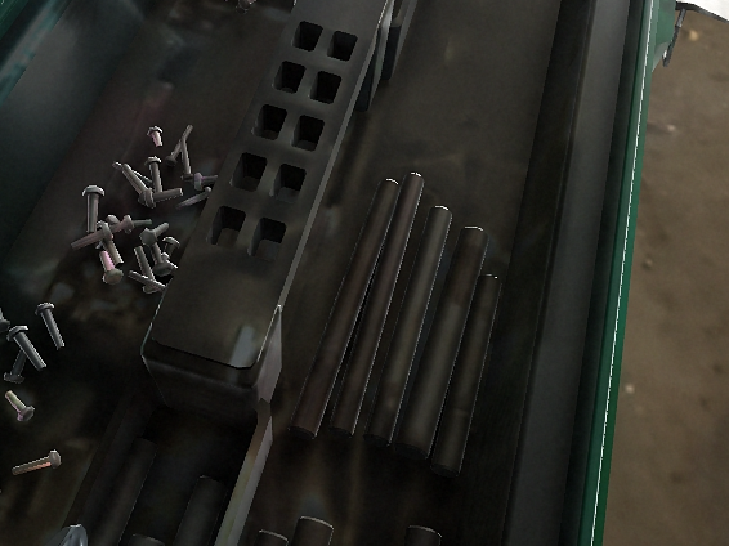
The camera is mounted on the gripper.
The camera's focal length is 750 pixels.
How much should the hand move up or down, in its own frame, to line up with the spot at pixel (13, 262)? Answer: 0.8 inches down.
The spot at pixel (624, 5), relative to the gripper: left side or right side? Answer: Right.
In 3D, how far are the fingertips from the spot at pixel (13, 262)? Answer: 7.5 inches.
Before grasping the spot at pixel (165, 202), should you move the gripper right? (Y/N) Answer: N.
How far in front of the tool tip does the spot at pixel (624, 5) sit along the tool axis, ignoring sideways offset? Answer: 8.2 inches.
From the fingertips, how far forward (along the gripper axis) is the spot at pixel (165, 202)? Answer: 6.3 inches.
